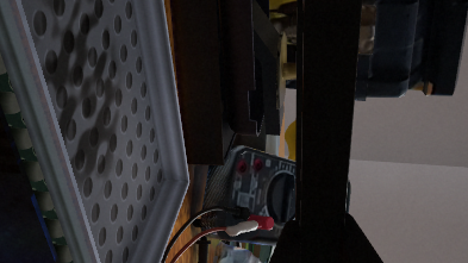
Please say if the red test lead plug at [256, 223] is on the left or right of the tool.
Options: right | left
=> left
Depth of the red test lead plug at [256, 223] from the viewer?
Options: 1.162 metres | 0.723 metres | 0.450 metres | 0.280 metres
=> 0.450 metres
